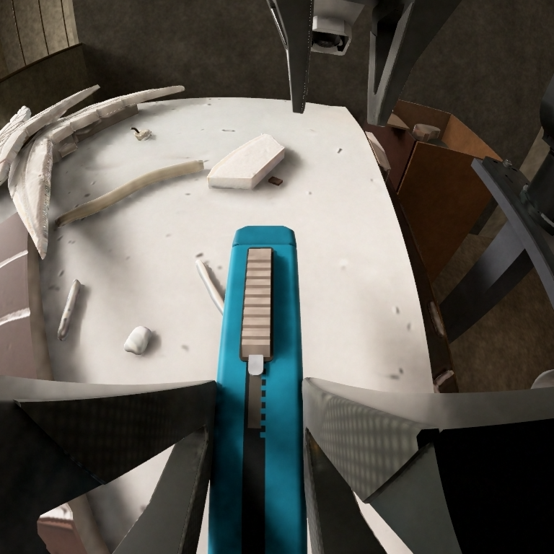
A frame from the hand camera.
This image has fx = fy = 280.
[request] How far in front of the tool tip does the beige curved strip @ (165,174) sit along the tool axis, ignoring sideways offset? Report lengths in centimeters. Use a full sentence.
[reply] The approach-axis offset between the TCP and the beige curved strip @ (165,174) is 12.0 centimeters.
[request] what in-plane offset gets the end effector aligned with the narrow blotchy strip @ (76,284) in the wrist cam view
Report lengths in centimeters. Use a full sentence.
[reply] Relative to where the gripper currently aims, the narrow blotchy strip @ (76,284) lies 10.3 centimeters to the left and 2.4 centimeters up.
[request] offset fingertips→the white offcut block, gripper frame, all three axes
Report lengths in centimeters. Use a full sentence.
[reply] Along the gripper's own axes, the white offcut block is offset from the fingertips by 2.2 centimeters to the left, 9.6 centimeters up and 11.7 centimeters forward.
[request] Would lining up on the white palm leaves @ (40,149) mean heading right?
[reply] No.
[request] How far do I shift left or right to line up with the beige curved strip @ (165,174)? Report lengths in centimeters. Use a full sentence.
[reply] The off-center distance of the beige curved strip @ (165,174) from the gripper centerline is 7.5 centimeters to the left.
[request] Tell me whether the jaws would still fall short of the narrow blotchy strip @ (76,284) once pushed 10 centimeters along their axis.
[reply] No.
[request] If the end effector travels 4 centimeters straight along where it's pointed, does it stop short of the white palm leaves?
[reply] Yes.
